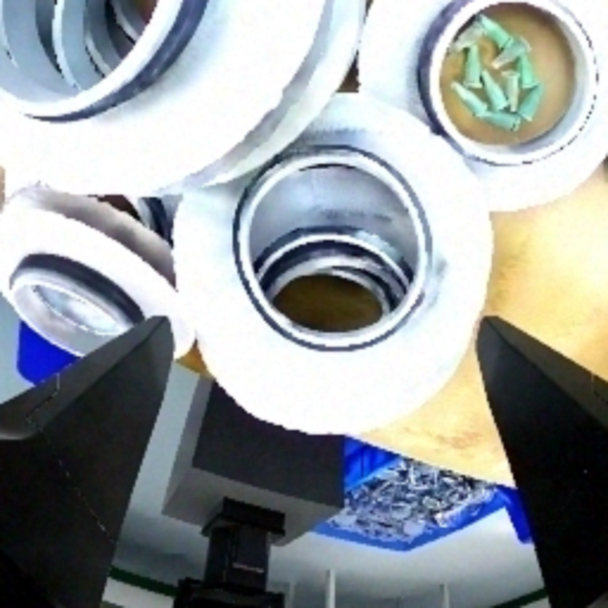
- distance from camera to the single ring at (390,70): 13cm
- the white ring at (60,255) range from camera: 15cm
- the spot at pixel (43,127) or the spot at pixel (338,93) farther away: The spot at pixel (338,93)
